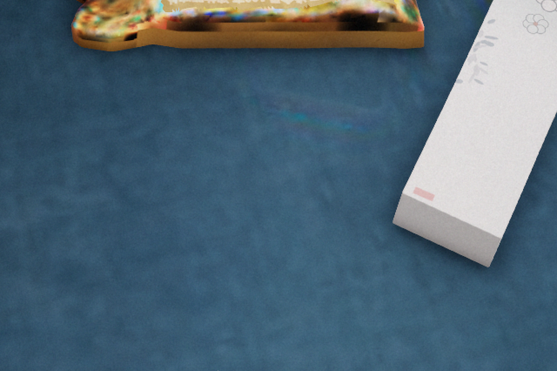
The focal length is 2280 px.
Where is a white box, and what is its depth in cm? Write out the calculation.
Location: (517, 70)
Opposite edges: (456, 79), (551, 122)
Span in the image = sqrt((551 - 456)^2 + (122 - 79)^2) = 104 px
Actual span ≈ 5.8 cm
Distance = focal length * actual span / span in the image = 2280 * 5.8 / 104 = 127.2 cm
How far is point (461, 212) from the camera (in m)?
1.237
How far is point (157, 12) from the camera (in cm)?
129.5
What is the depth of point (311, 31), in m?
1.310
